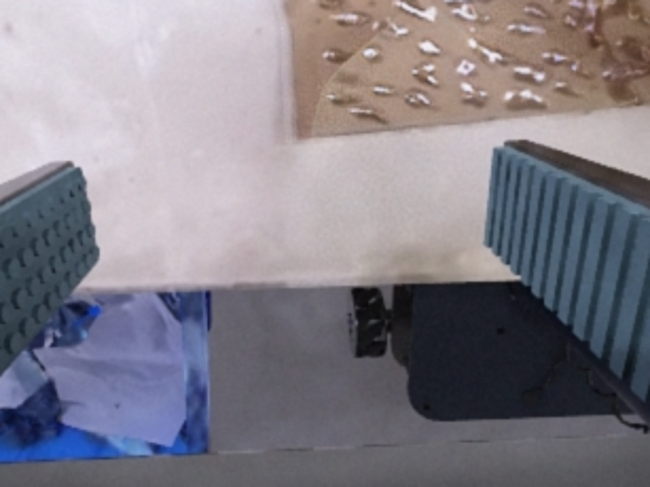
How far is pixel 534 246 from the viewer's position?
8.8 cm

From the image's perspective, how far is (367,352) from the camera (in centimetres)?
96.8

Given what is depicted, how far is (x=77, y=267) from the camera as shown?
3.53 inches

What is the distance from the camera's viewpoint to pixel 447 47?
0.17 metres

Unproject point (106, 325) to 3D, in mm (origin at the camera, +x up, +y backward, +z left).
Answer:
(-69, -414, 202)

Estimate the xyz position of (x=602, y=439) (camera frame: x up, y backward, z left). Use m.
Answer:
(-0.010, -0.027, -0.014)

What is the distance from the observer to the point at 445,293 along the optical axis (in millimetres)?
780

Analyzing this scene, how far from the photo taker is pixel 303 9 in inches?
6.18

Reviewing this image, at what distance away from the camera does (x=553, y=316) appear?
0.69 m

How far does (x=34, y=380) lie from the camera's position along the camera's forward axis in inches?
17.14

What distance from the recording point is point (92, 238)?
3.89 inches

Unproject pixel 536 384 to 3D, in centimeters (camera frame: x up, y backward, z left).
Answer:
(-23.0, -87.4, -34.9)
